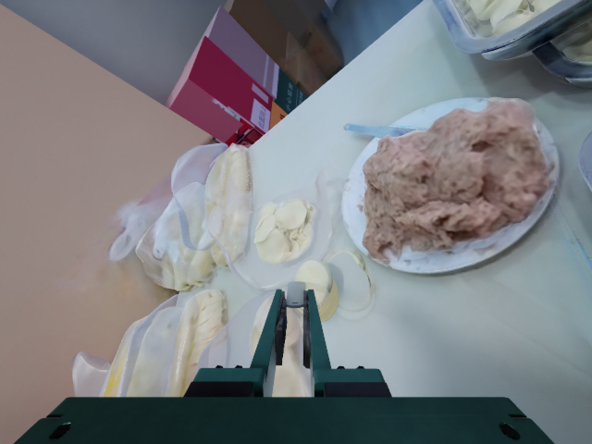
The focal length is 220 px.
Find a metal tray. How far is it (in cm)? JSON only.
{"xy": [562, 65], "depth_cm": 19.7}
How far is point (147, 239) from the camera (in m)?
0.66
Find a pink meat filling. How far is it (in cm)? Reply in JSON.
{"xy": [426, 197], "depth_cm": 23.3}
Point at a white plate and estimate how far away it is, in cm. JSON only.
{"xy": [355, 173], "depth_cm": 35.9}
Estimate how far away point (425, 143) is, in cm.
23.6
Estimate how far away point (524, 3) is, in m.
0.21
